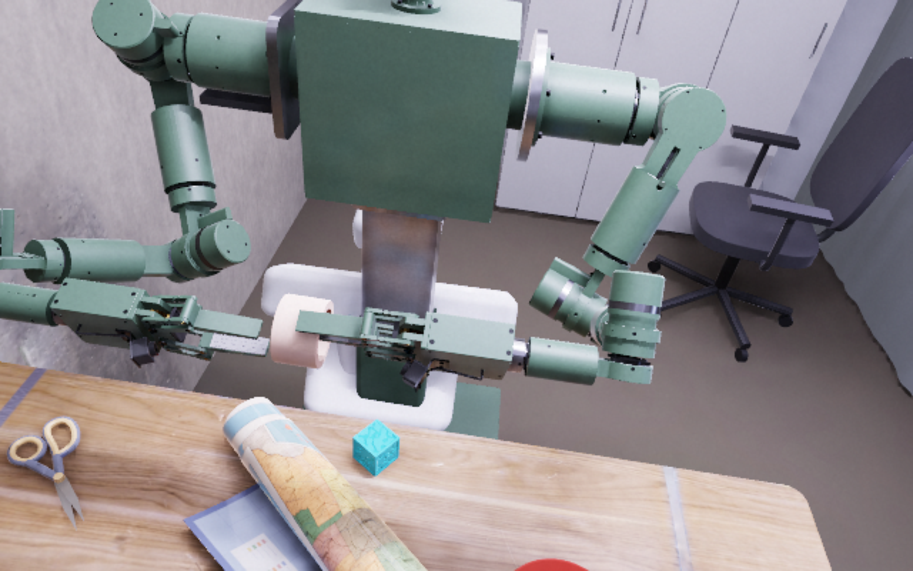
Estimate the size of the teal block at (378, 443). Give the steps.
True span ~ 6.9 cm
Edges: (359, 463), (391, 431)
Span in the image = sqrt((391 - 359)**2 + (463 - 431)**2) = 45 px
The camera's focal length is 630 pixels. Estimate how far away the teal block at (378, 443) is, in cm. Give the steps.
Distance = focal length * true span / span in the image = 630 * 6.9 / 45 = 96.6 cm
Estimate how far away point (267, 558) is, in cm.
83.2
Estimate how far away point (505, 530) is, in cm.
91.1
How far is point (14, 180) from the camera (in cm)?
121.5
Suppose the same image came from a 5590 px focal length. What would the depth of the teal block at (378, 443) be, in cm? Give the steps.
Distance = focal length * true span / span in the image = 5590 * 6.9 / 45 = 857.1 cm
